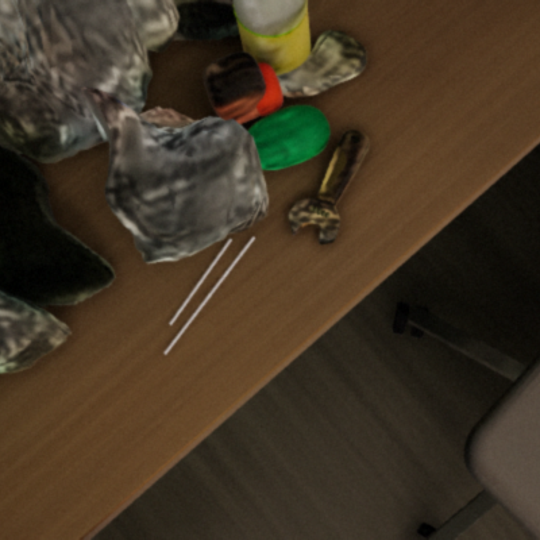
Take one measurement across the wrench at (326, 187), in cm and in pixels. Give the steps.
True size ≈ 10.3 cm
Edge pixels: (312, 226), (347, 131)
Size in the image = √((347 - 312)² + (226 - 131)²) = 101 px
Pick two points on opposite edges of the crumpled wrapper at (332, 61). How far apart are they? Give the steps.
True size ≈ 8.7 cm
Edge pixels: (295, 97), (356, 39)
Size in the image = √((356 - 295)² + (97 - 39)²) = 84 px
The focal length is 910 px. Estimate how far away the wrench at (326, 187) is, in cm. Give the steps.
Distance from the camera = focal length × true size / size in the image = 910 × 10.3 / 101 = 92.8 cm
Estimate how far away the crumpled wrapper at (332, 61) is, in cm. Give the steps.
Distance from the camera = focal length × true size / size in the image = 910 × 8.7 / 84 = 94.2 cm
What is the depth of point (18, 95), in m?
0.821
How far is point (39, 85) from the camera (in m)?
0.845
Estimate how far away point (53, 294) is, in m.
0.841
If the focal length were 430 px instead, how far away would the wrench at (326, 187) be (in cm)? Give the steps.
Distance from the camera = focal length × true size / size in the image = 430 × 10.3 / 101 = 43.9 cm
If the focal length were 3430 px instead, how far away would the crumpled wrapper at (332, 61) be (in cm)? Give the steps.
Distance from the camera = focal length × true size / size in the image = 3430 × 8.7 / 84 = 355.2 cm
